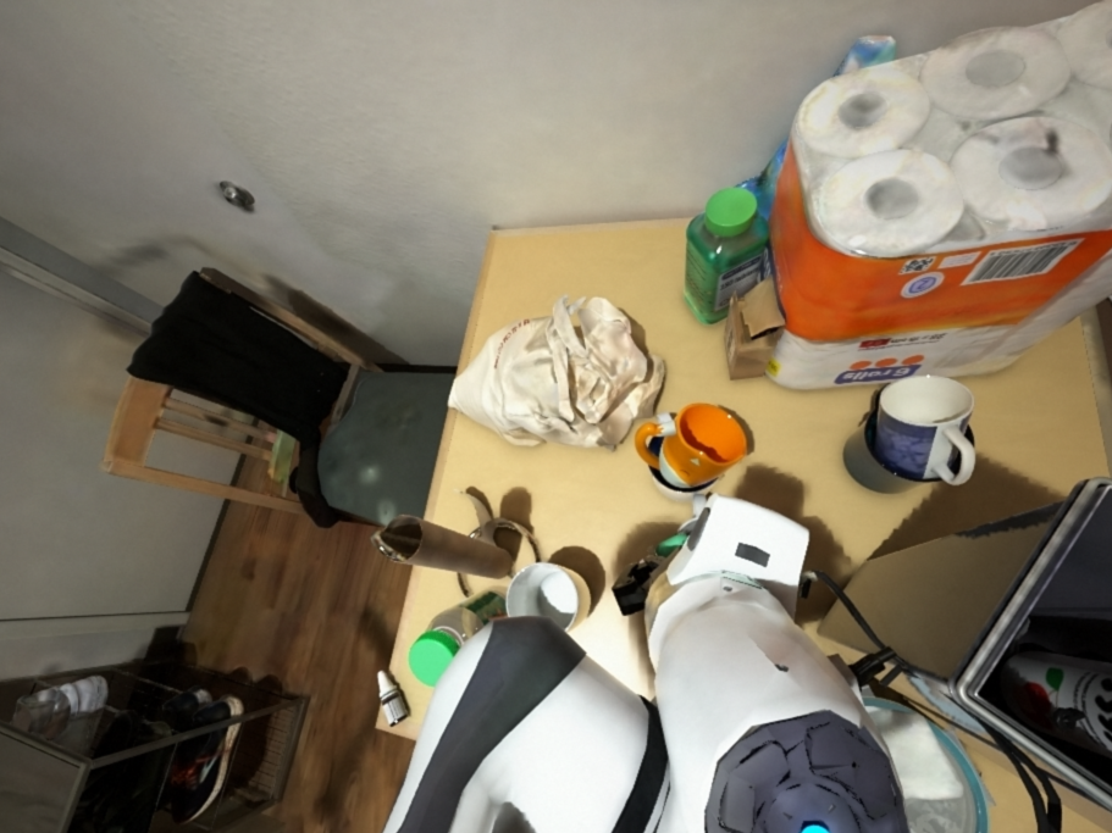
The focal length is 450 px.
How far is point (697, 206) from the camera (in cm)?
78.9
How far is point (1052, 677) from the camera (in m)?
0.308
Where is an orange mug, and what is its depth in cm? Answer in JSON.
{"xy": [698, 442], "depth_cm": 58.8}
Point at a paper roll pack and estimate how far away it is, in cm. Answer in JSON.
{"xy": [1055, 138], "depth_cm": 37.4}
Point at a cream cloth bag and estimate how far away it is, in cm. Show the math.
Location: (538, 403)
Edges: (503, 438), (629, 324)
Apparent size = √((629 - 503)² + (438 - 324)²) = 170 px
True size ≈ 25.5 cm
Distance from the camera = focal length · true size / apparent size = 450 · 25.5 / 170 = 67.5 cm
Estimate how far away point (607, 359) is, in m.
0.619
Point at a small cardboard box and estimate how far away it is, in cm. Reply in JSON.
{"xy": [759, 314], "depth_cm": 56.8}
